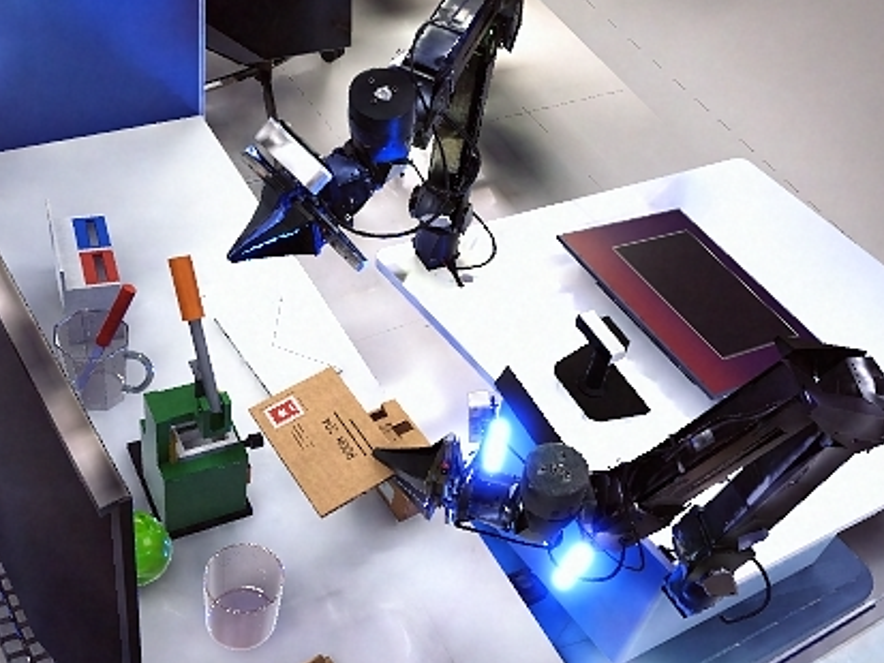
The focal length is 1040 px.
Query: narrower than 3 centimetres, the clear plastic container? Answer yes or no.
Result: no
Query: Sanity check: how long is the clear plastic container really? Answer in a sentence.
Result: The longest measurement of the clear plastic container is around 10.8 centimetres.
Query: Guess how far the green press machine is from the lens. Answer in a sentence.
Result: The z-distance from the camera to the green press machine is 108.4 centimetres.
